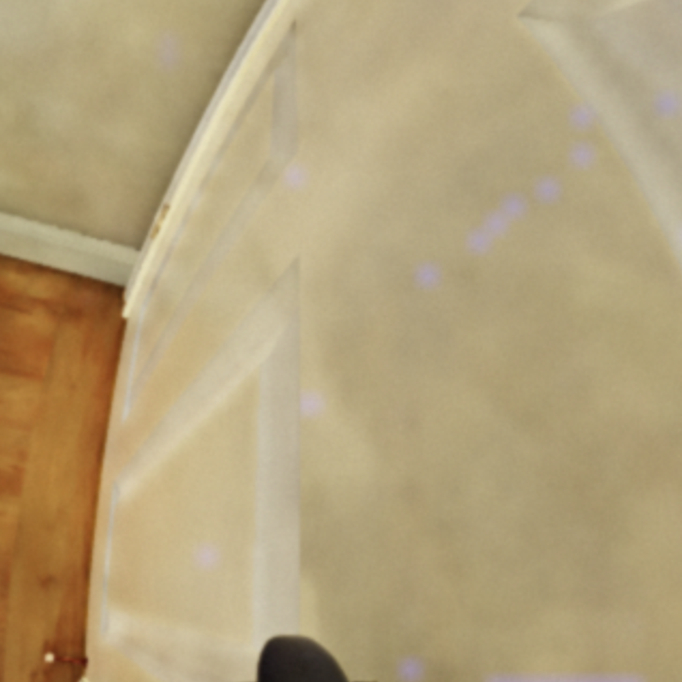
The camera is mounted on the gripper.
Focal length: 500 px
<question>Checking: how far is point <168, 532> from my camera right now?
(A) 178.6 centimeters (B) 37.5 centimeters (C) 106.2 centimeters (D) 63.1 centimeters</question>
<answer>B</answer>
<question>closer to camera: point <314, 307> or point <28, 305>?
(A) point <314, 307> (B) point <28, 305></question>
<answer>A</answer>
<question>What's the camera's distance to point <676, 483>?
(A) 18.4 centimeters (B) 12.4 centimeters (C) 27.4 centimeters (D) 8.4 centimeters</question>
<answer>D</answer>
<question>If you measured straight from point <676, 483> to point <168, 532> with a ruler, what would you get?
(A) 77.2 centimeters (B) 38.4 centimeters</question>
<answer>B</answer>
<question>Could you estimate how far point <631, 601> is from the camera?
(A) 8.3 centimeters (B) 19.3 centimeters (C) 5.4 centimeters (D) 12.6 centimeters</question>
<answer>A</answer>
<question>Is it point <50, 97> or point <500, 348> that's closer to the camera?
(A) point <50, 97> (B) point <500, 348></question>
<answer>B</answer>
